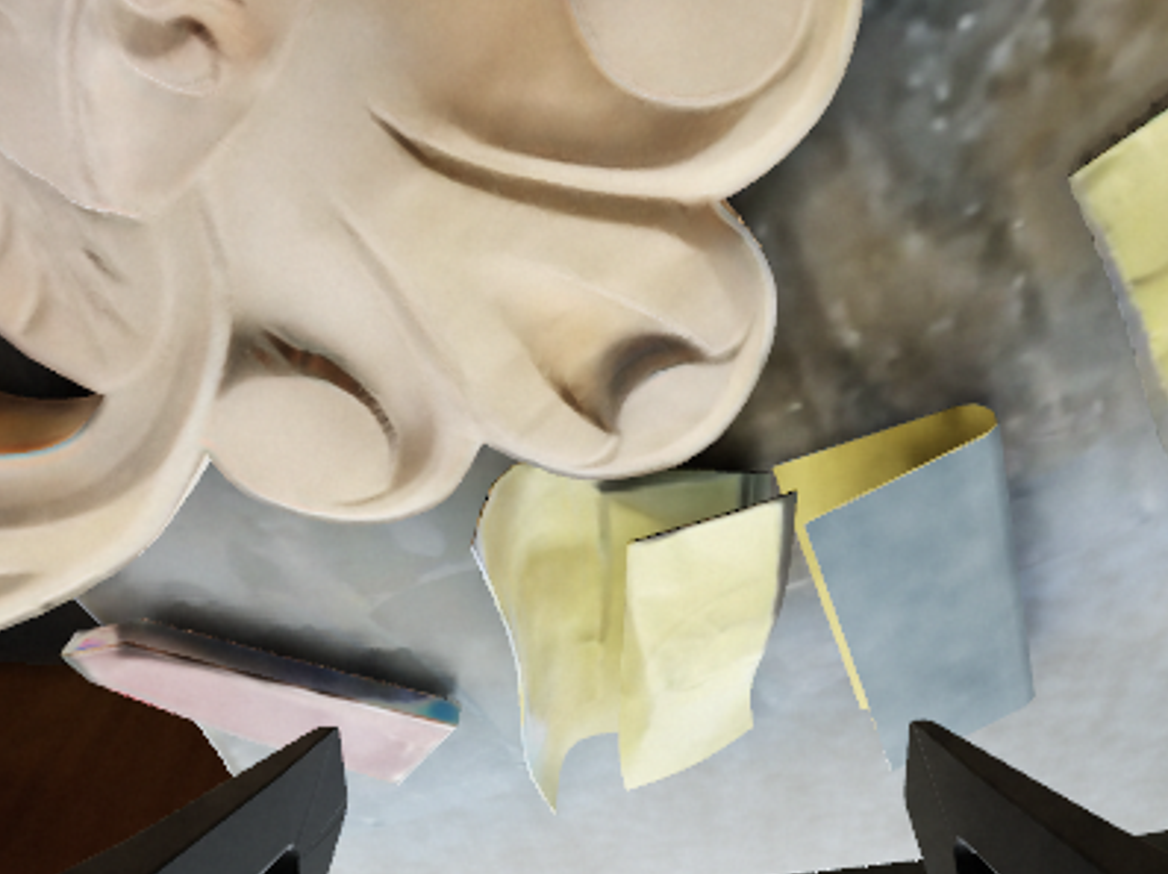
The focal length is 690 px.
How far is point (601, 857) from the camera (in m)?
0.28
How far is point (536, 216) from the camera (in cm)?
11.1
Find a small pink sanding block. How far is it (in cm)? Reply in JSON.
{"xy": [210, 666], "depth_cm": 18.8}
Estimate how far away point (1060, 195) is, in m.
0.14
